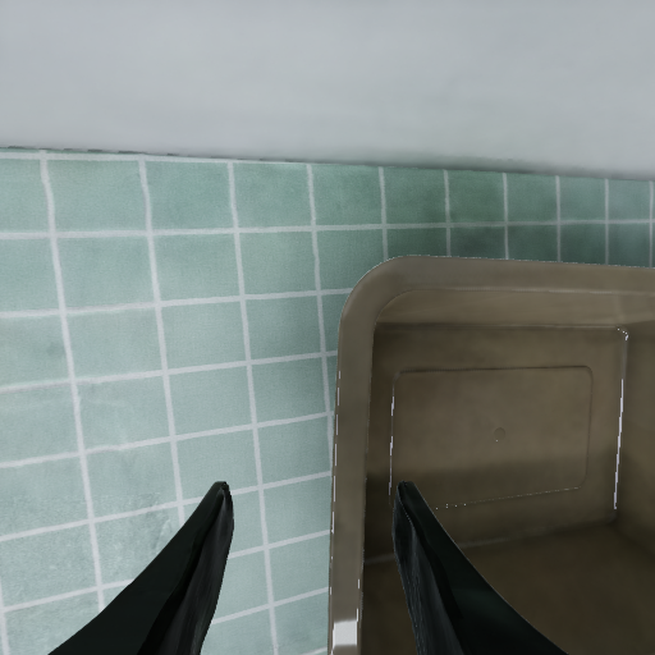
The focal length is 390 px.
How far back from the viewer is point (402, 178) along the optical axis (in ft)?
0.842

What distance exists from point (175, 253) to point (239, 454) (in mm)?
126

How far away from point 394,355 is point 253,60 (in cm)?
18.2

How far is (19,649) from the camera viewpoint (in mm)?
213

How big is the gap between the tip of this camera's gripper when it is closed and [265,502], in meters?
0.128

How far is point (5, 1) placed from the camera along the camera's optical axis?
4.26 inches

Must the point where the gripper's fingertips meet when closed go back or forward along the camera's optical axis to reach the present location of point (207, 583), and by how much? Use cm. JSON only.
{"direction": "back", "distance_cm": 2.5}

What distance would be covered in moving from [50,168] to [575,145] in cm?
29.9

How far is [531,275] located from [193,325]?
0.594ft

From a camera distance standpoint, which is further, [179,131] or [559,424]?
[559,424]

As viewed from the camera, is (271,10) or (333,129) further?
(333,129)

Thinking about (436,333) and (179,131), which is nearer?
(179,131)

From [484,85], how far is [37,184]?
0.221 metres

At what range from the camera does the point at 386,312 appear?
220mm

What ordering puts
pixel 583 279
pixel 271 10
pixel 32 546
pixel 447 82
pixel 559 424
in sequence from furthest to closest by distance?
pixel 559 424 → pixel 32 546 → pixel 583 279 → pixel 447 82 → pixel 271 10

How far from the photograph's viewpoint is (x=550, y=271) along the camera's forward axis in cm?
18.4

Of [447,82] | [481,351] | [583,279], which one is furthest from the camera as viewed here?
[481,351]

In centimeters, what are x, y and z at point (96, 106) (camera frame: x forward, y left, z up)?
(16.7, 9.9, 9.5)

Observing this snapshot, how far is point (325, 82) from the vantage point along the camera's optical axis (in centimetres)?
15.6

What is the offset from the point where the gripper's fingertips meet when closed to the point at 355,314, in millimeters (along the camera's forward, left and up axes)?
(25, -15, 65)

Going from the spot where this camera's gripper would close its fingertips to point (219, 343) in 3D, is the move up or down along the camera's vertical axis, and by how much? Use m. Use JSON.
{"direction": "up", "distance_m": 0.050}

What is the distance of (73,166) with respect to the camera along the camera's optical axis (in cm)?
20.5

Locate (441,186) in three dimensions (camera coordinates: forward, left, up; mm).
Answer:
(264, -78, 96)

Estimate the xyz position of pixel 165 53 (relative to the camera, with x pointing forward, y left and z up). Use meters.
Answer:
(0.133, 0.056, 0.094)

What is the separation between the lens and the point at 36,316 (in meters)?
0.206

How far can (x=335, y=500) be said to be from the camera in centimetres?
16.2

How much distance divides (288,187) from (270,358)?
106mm
